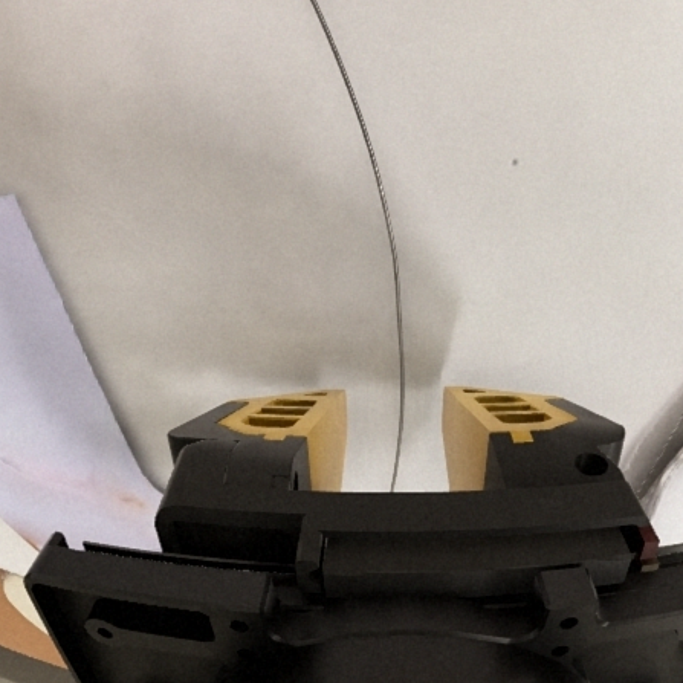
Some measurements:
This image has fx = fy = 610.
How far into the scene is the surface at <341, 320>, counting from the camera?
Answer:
~165 millimetres
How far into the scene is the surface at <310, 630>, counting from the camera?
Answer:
~71 millimetres
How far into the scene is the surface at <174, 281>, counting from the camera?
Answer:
~163 millimetres
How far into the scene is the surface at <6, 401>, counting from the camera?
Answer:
~199 millimetres
